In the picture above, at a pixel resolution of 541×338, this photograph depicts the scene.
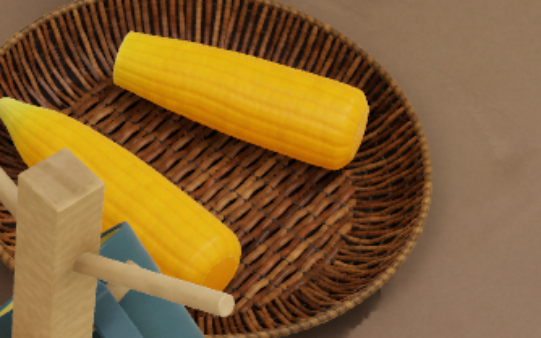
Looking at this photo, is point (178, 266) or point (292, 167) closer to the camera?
point (178, 266)

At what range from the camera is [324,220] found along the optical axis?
1324 millimetres

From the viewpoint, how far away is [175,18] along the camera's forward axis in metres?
1.40

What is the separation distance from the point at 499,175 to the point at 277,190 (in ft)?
0.47

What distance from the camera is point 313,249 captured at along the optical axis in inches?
51.44

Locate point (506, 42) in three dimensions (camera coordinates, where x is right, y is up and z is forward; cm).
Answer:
(15.3, 8.2, 145.1)

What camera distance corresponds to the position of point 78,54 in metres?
1.38

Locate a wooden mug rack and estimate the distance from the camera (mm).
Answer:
(67, 212), 875 mm

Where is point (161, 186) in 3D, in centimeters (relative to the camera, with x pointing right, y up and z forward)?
(-6.1, -1.0, 125.6)

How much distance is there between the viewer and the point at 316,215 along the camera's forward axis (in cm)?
132.4

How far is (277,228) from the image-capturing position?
1.32 metres

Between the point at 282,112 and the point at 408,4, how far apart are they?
0.19 metres

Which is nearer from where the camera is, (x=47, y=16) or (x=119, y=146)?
(x=119, y=146)

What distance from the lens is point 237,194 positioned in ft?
4.36

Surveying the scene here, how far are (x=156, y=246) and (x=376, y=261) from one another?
136mm

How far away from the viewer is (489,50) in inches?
56.87

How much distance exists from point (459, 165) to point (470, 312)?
0.377ft
